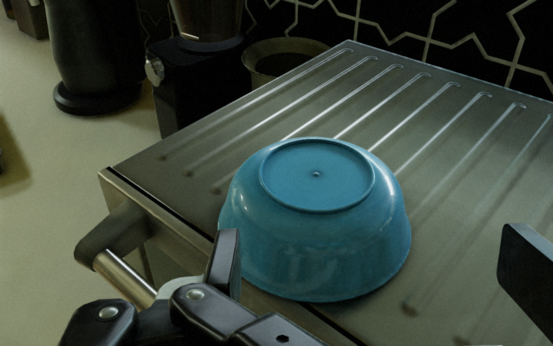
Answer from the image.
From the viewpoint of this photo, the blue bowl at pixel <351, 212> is 242 mm away.
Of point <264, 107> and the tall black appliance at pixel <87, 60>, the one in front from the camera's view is point <264, 107>.
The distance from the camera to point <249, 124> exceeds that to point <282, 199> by 128 mm.
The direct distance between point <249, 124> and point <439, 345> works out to 219 mm.
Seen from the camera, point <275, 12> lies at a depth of 746 mm.
